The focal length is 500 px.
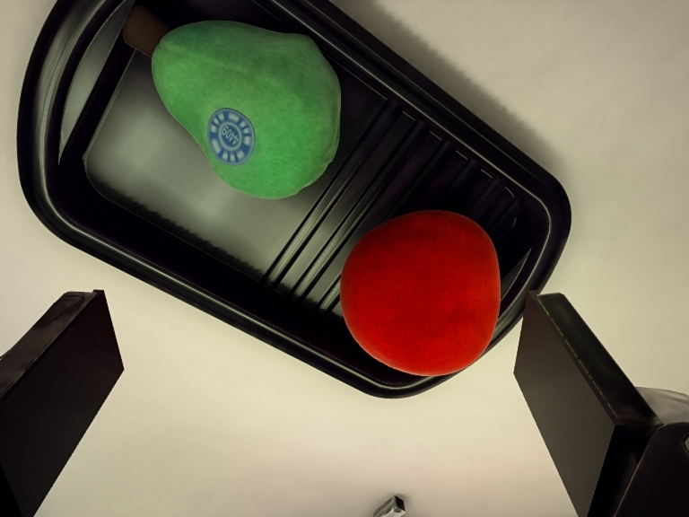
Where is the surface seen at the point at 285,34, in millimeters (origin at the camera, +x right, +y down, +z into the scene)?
(-23, -87, 195)

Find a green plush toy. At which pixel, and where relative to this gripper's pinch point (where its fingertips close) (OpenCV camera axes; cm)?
(271, 148), offset (-2.1, -5.0, 6.8)

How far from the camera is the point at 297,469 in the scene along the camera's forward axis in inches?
13.73

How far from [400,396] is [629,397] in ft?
0.74

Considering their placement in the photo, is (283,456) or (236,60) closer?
(236,60)

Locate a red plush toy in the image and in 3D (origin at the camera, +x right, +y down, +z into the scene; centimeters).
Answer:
[407, 302], at (2.6, 1.8, 20.9)

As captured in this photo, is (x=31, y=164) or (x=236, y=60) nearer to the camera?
(x=236, y=60)

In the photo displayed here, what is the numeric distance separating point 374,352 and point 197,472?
0.19 m

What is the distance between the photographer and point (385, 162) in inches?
10.07

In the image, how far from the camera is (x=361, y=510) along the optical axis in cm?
37.2

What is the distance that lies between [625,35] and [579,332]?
0.709 ft

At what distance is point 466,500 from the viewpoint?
0.38 metres

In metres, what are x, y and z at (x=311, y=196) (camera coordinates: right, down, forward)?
(-0.017, -0.032, 0.261)

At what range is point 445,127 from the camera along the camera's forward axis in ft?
0.72

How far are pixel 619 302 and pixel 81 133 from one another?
0.31m

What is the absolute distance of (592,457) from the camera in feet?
0.24

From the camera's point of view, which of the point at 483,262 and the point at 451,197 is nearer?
the point at 483,262

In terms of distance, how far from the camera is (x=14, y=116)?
0.23 meters

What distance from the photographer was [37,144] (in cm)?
21.0
